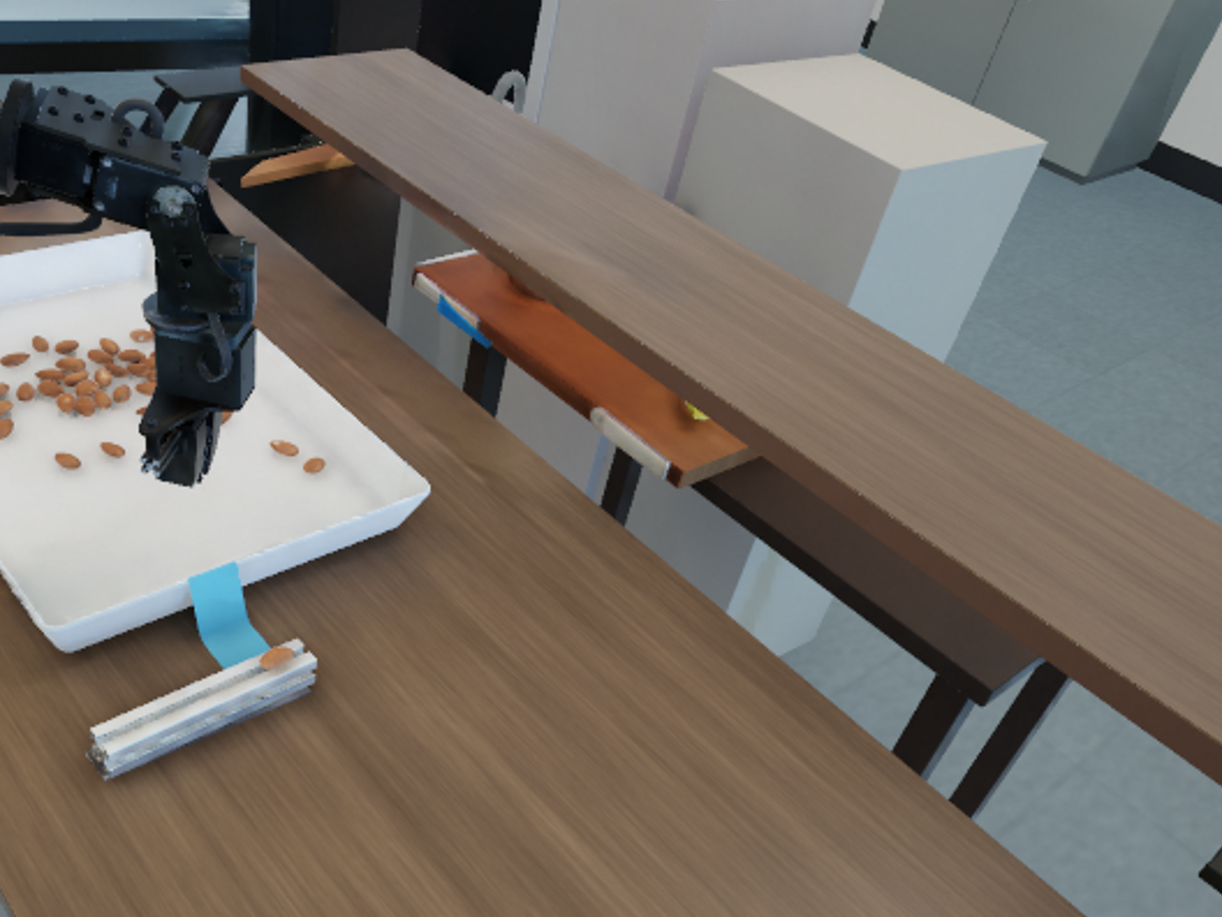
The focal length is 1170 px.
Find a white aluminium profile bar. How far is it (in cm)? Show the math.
Pixel: (153, 739)
Endpoints: (87, 759), (316, 659)
Apparent span = sqrt((316 - 87)**2 + (759 - 659)**2) = 250 px
Real span ~ 12.6 cm
Depth = focal length * real span / apparent span = 1170 * 12.6 / 250 = 59.0 cm
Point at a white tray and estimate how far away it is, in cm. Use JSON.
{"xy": [8, 492], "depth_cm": 72.7}
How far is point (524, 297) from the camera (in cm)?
116.3
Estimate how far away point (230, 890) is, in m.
0.545
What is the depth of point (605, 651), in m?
0.705
